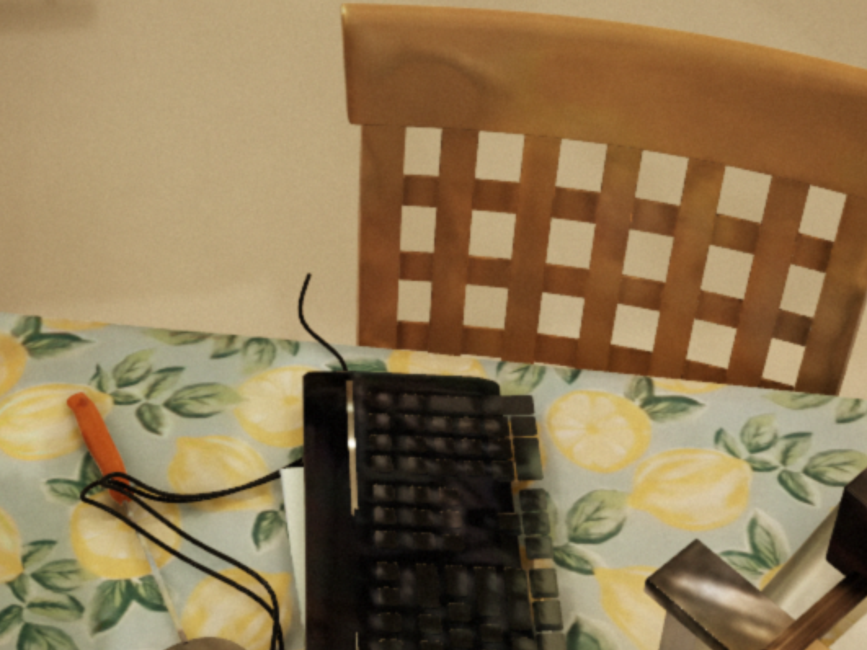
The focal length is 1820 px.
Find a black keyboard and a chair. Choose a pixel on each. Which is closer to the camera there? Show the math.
Black keyboard: pixel (404, 580), depth: about 112.9 cm
Chair: pixel (861, 147), depth: about 126.6 cm
Compare the depths: 112.9 < 126.6
Answer: black keyboard
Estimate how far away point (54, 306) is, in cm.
239.9
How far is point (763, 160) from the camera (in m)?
1.297
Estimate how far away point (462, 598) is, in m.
1.123
